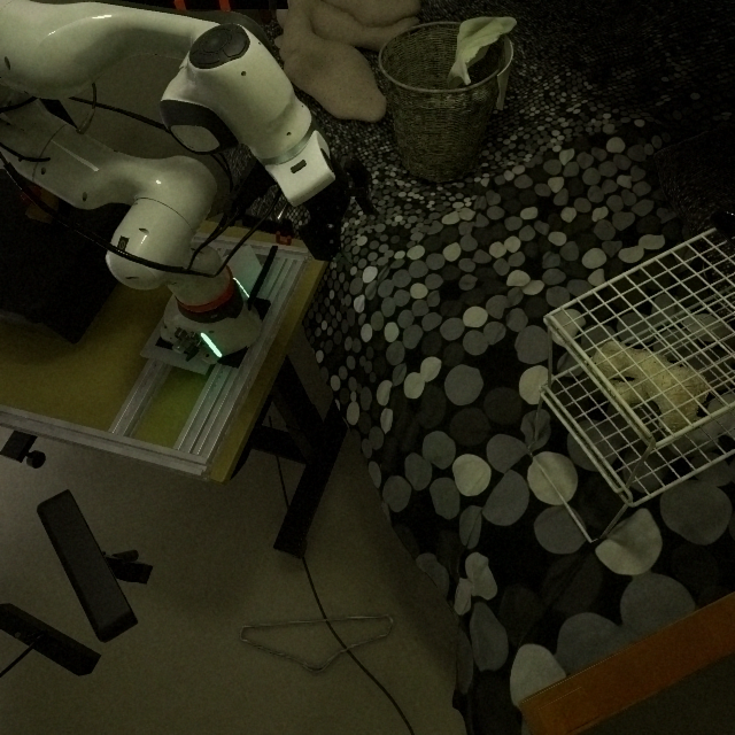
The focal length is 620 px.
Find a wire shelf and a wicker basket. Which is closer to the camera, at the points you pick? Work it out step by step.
Wire shelf: pixel (594, 377), depth: about 84.8 cm
Wicker basket: pixel (453, 145), depth: about 142.3 cm
Compare the depths: 84.8 < 142.3
Answer: wire shelf
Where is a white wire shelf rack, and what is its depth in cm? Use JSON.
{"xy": [628, 501], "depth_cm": 92.5}
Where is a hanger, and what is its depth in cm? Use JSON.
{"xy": [289, 623], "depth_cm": 182.8}
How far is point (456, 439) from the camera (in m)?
1.230
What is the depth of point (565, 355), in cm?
125.9
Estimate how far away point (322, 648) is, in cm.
178.8
